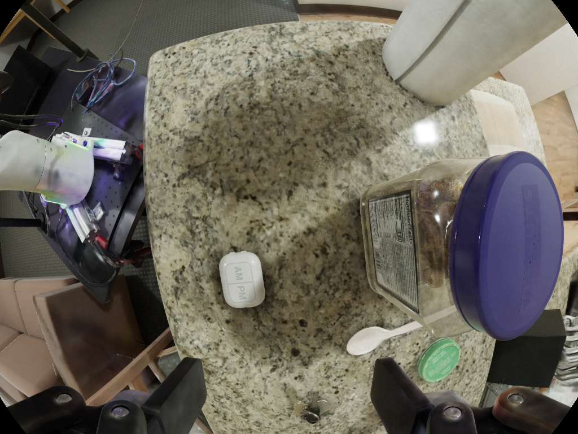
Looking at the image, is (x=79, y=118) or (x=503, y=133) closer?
(x=503, y=133)

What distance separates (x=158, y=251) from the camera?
0.818ft

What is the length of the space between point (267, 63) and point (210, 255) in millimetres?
246

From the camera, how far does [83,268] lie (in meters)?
0.468

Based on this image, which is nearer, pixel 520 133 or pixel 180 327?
pixel 180 327

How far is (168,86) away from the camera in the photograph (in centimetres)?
25.3

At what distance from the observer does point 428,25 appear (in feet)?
0.501

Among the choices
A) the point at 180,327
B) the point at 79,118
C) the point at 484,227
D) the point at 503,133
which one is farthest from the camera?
the point at 79,118

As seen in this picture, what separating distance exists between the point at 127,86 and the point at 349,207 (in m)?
0.675

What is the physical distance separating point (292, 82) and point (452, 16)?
20.1cm

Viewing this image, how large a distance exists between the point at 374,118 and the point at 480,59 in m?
0.151

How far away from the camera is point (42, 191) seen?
0.931ft

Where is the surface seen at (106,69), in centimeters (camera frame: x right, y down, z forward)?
(-58.3, -47.2, 48.1)

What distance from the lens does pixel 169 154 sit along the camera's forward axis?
0.252 metres

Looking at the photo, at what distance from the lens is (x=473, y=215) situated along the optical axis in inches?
3.45

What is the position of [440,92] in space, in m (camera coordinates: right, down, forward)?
(0.193, -0.158, 0.226)

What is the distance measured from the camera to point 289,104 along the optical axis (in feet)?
0.836
